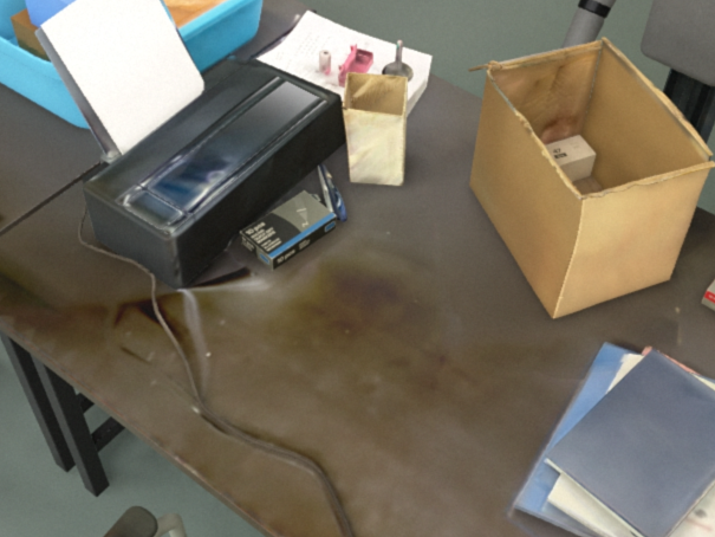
Need the farther of the small rectangular box @ (303, 222) and the navy blue notebook @ (635, 471) from the camera. Tell me briefly.
Answer:
My answer is the small rectangular box.
Need the farther of the small open-topped container @ (368, 148) and the spot at pixel (687, 200) from the camera. Tell me briefly.
Answer:
My answer is the small open-topped container @ (368, 148).
Need the farther of the spot at pixel (572, 135) and the spot at pixel (200, 402) from the camera. Tell me briefly.
Answer:
My answer is the spot at pixel (572, 135).
